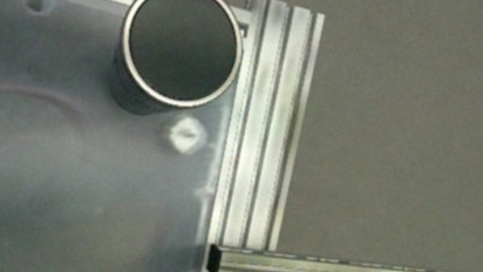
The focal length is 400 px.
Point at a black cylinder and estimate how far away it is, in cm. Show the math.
Location: (148, 68)
Edge pixels: (118, 35), (239, 68)
Size in pixels = √((239 − 118)² + (68 − 35)²) = 125 px
Real size ≈ 6.7 cm
Distance = focal length × real size / size in pixels = 400 × 6.7 / 125 = 21.4 cm
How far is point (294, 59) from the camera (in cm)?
46.0
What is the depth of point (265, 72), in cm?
45.3
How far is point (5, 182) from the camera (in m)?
0.396
